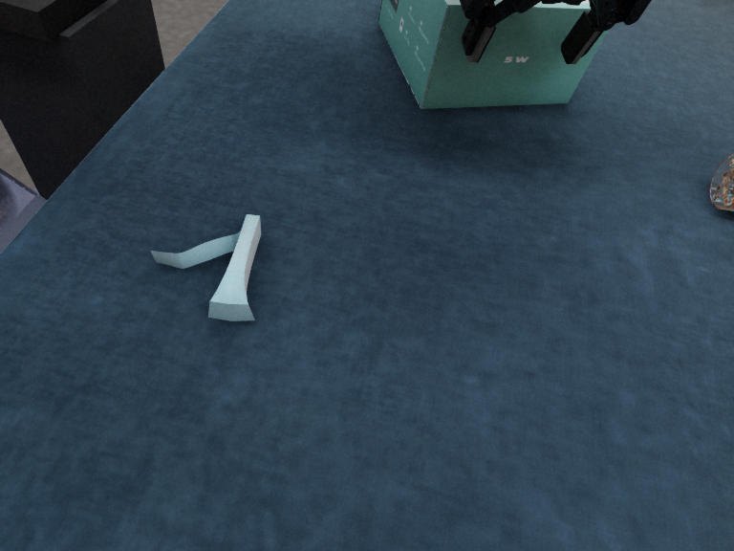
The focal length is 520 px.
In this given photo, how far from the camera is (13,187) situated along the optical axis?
0.56 meters

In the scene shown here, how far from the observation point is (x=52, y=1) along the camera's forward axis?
0.48 metres

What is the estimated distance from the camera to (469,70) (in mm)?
467

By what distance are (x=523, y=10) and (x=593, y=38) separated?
0.09 meters

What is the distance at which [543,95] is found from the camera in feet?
1.67

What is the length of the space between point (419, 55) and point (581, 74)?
6.30 inches

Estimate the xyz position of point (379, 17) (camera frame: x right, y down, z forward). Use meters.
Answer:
(0.014, -0.284, 0.572)

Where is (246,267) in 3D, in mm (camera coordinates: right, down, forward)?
(-77, -5, 332)

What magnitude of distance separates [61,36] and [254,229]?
331 millimetres

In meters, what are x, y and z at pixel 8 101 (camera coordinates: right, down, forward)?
(-0.408, -0.197, 0.590)

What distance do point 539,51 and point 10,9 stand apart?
0.48 meters

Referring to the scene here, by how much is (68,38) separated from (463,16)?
373 millimetres

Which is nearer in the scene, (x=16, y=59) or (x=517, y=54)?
(x=517, y=54)

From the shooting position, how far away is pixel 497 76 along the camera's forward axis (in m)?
0.48

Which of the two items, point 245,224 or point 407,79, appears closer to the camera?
point 245,224

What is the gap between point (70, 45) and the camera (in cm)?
50.4

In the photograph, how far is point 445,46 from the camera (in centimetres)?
44.3

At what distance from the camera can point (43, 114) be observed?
23.19 inches

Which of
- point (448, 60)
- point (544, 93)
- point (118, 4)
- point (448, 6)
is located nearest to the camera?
point (448, 6)

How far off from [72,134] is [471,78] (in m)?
0.46

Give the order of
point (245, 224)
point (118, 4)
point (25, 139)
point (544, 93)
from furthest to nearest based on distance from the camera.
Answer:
point (25, 139)
point (118, 4)
point (544, 93)
point (245, 224)

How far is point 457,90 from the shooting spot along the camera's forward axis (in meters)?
0.48
